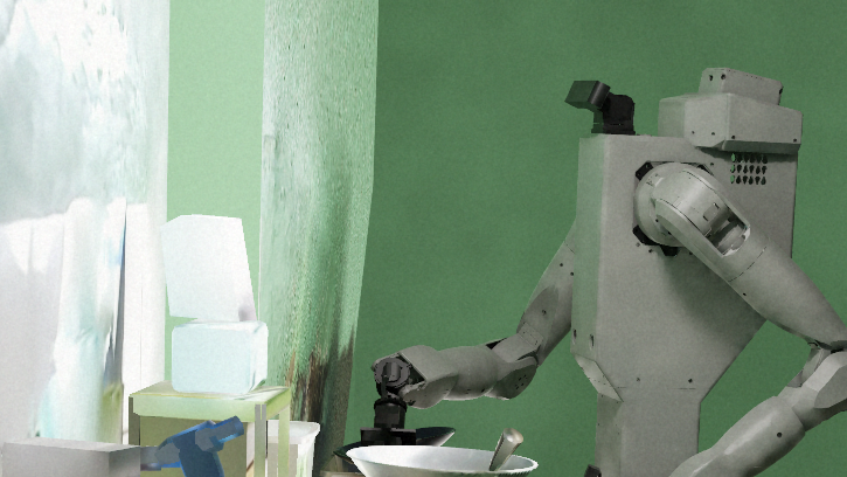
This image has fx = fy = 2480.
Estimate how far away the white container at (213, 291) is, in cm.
342.2
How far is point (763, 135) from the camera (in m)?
4.63
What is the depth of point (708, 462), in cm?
454.7
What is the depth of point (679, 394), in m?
4.71
